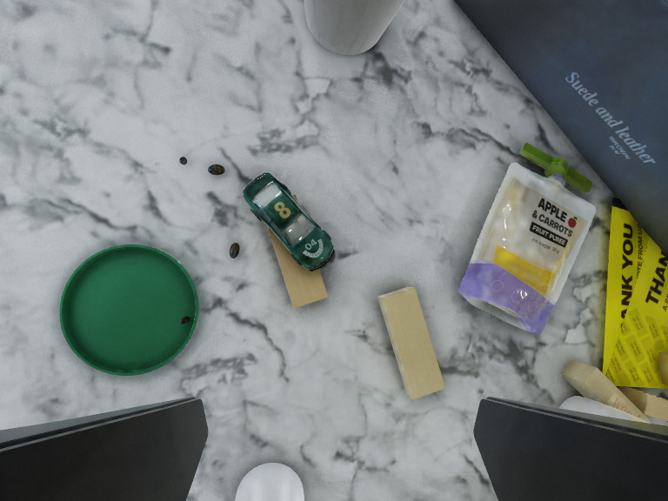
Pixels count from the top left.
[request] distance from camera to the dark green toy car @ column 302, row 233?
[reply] roughly 24.8 cm
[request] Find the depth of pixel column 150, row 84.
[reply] roughly 27.0 cm
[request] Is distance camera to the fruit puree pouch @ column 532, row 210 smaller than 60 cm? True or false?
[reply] true
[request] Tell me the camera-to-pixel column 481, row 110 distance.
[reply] roughly 30.0 cm
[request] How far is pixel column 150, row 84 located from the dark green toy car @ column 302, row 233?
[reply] roughly 15.4 cm
